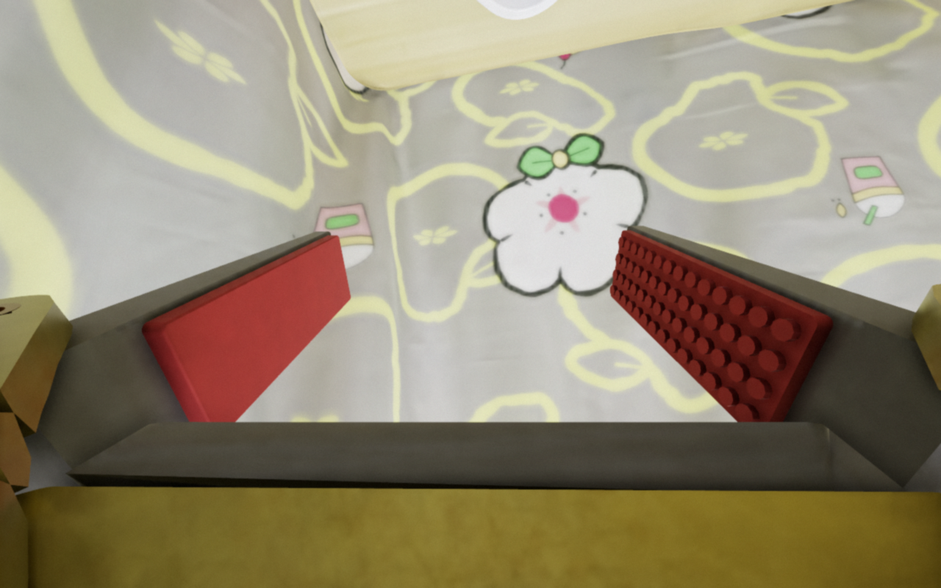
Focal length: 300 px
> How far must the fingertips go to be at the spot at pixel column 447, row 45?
15.7 inches
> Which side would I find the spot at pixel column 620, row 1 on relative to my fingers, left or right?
right
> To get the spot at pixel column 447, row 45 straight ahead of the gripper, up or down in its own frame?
up
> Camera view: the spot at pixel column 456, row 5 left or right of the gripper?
left
